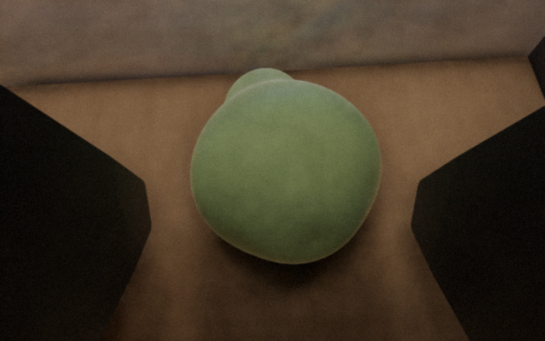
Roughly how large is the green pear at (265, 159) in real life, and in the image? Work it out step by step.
Physical size ≈ 3.6 cm
Opposite edges: (203, 128), (369, 211)
Size in the image = √((369 - 203)² + (211 - 128)²) = 186 px
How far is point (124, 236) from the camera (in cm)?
7.6
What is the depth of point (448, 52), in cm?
13.1
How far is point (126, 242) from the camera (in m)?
0.078
